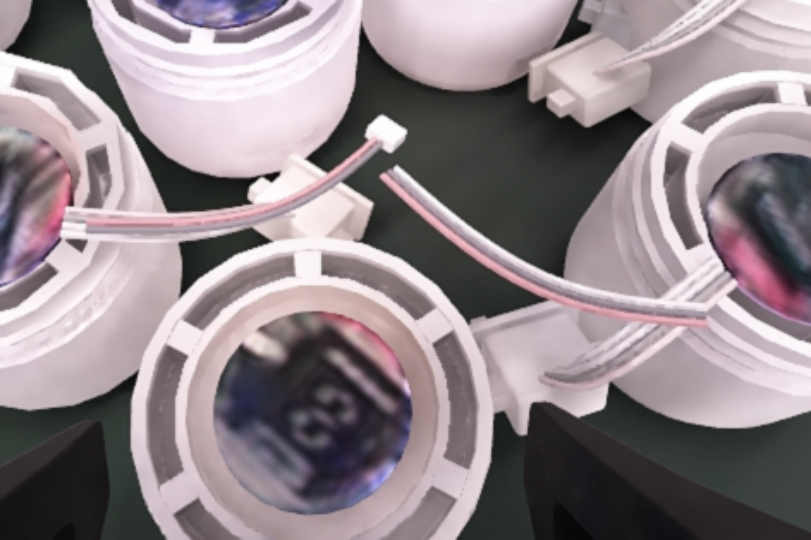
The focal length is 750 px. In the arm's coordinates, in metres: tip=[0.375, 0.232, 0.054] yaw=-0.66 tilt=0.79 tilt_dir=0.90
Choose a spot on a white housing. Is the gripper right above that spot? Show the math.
White housing: at (210, 43)
Going straight down, the gripper lands at: (318, 470)
Offset right in the image ~ -0.019 m
Offset up in the image ~ 0.067 m
Image right, in the arm's axes = (cos(yaw), sin(yaw)) = (cos(-0.66), sin(-0.66)) = (0.790, -0.613)
Image up, in the arm's axes = (-sin(yaw), cos(yaw)) = (0.613, 0.790)
Move = offset right * image right + offset up * image up = -0.019 * (0.790, -0.613) + 0.067 * (0.613, 0.790) = (0.026, 0.065) m
Goal = tip + move = (0.375, 0.232) + (0.026, 0.065) = (0.401, 0.297) m
Distance to move = sqrt(0.026**2 + 0.065**2) = 0.070 m
Lined up (within 0.02 m)? 0.070 >= 0.02, so no
